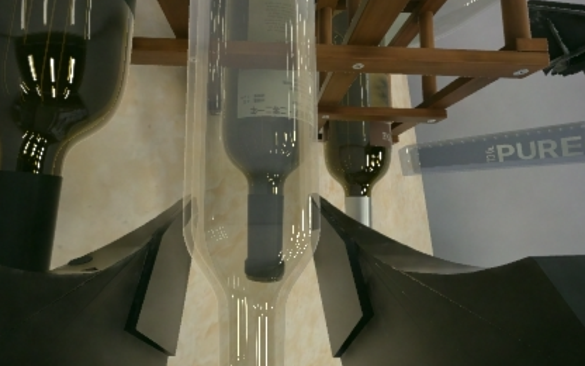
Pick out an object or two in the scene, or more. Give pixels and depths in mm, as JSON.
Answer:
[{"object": "clear glass bottle", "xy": [229, 38], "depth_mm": 114}]

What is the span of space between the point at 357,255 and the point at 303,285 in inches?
12.64

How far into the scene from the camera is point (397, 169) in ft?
2.239

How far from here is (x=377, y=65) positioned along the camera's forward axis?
19.6 centimetres

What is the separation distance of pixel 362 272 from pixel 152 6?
0.913 feet

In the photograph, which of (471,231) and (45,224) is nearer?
(45,224)

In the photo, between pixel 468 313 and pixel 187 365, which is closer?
pixel 468 313

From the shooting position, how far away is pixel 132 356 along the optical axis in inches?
3.01

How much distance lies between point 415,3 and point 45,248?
374 millimetres

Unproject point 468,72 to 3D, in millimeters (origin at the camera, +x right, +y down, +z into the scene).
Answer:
(111, -74, 212)

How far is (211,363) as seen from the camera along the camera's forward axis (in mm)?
276

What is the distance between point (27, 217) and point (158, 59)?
118mm

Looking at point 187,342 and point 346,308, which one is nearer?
point 346,308

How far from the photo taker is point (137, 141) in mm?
226

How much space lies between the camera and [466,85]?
10.05 inches

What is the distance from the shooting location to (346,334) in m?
0.099

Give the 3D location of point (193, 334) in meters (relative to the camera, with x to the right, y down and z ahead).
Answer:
(-0.092, 0.133, 0.261)

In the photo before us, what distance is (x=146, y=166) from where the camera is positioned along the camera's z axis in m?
0.232
